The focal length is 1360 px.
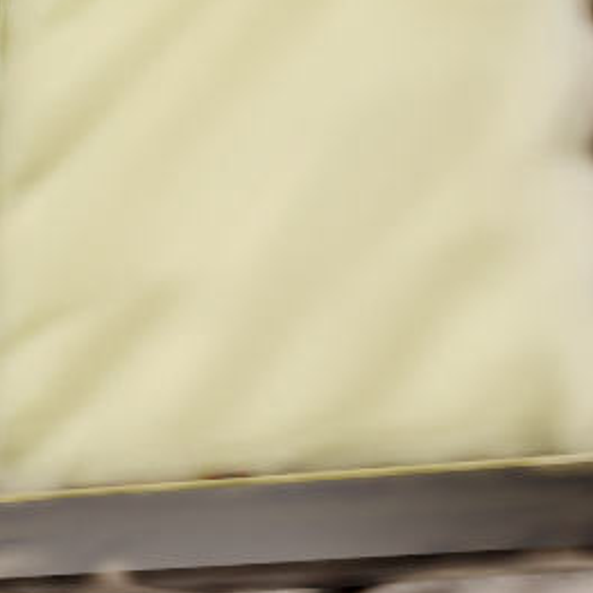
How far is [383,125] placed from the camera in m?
0.136

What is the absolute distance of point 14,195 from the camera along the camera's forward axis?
5.58 inches

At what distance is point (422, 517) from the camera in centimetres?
11.6

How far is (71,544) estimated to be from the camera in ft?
0.402

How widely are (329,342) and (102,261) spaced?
0.99 inches

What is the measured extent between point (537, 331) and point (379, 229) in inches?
0.73

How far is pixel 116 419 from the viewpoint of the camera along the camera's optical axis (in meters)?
0.131

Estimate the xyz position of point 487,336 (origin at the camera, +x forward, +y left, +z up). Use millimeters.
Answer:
(126, -18, -4)

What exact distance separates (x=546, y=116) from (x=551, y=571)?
0.044 metres

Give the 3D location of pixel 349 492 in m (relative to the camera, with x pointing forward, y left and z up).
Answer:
(0.118, -0.005, -0.017)

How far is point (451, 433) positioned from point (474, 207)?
0.073 ft

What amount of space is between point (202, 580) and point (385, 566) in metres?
0.016

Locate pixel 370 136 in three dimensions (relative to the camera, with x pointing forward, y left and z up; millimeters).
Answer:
(136, -7, 16)

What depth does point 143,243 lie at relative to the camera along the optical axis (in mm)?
137

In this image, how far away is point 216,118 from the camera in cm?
14.0

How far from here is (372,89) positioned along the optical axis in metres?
0.137

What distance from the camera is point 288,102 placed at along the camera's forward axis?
13.9cm
